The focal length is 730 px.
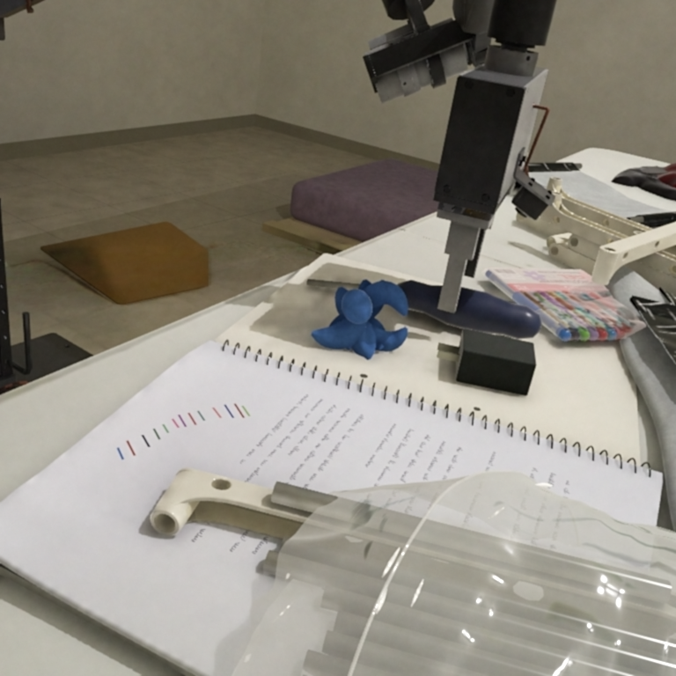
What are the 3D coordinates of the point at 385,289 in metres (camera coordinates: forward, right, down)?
(0.539, 0.036, -0.036)

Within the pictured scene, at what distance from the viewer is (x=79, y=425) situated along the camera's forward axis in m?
0.42

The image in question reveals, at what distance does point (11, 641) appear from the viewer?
0.945 ft

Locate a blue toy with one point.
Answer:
(357,312)

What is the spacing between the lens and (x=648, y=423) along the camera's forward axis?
51.3 centimetres

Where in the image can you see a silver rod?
(300, 496)

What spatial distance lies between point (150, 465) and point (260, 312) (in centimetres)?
22.0

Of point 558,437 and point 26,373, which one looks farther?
point 26,373

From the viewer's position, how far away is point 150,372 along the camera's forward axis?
1.582 feet

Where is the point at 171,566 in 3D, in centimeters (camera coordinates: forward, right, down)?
(31.7, -7.3, 9.9)

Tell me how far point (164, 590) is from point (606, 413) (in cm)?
33.8

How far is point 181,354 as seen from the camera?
510 mm

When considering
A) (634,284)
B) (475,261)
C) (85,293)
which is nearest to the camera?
(475,261)

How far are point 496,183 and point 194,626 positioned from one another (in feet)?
1.09

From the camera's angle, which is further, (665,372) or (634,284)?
(634,284)

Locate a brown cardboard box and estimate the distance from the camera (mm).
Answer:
(130, 288), 2410 mm

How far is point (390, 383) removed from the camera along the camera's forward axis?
50.5cm

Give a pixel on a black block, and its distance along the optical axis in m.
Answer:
[518, 360], 0.506 m

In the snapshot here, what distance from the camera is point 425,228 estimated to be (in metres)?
0.85

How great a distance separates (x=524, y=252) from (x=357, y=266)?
230 mm

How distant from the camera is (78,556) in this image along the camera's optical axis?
0.31 m
